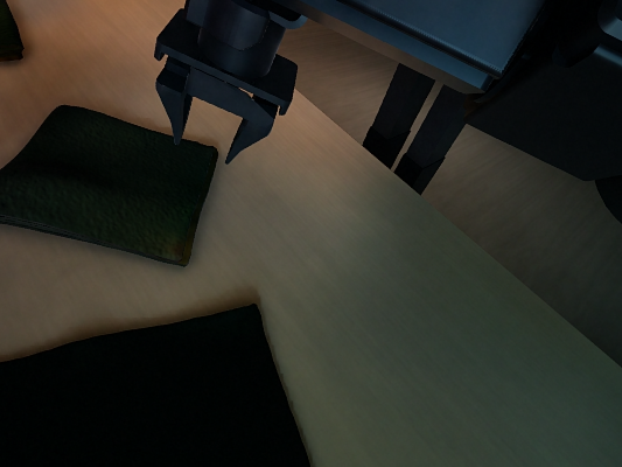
Estimate how far from the lens the folded dark green towel at pixel (111, 162) is. (Unit: inches) Number only.
13.6
Estimate how far from the lens the surface at (503, 388) is. (Unit: inches) Number only.
12.4
Estimate how far from the lens the surface at (536, 23) is. (Unit: inches) Number only.
6.4
Estimate how far from the lens the surface at (515, 194) is. (Unit: inches) Number only.
71.5
Estimate how far from the lens the surface at (581, 132) is. (Unit: inches) Number only.
6.9
Estimate how far from the lens the surface at (210, 276) is. (Unit: inches) Number only.
12.3
When you look at this picture and think about how far things are from the camera, which would you say is nearer, the surface at (447, 192) or the surface at (467, 143)?
surface at (447, 192)
What is the distance between the surface at (581, 132) and the folded dark green towel at pixel (111, 162), measured point to point? (Unit: inches) Number only.
14.0
